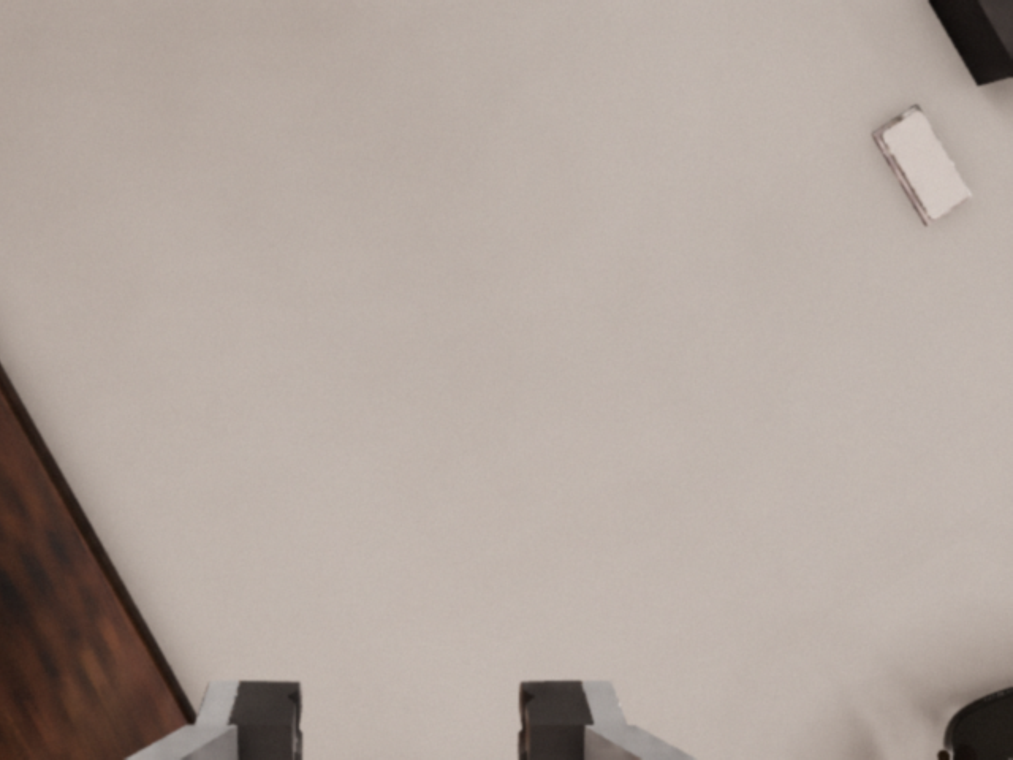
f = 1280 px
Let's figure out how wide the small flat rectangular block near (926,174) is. 16 mm
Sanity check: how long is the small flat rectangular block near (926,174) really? 31 mm
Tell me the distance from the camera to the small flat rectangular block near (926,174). 371 mm
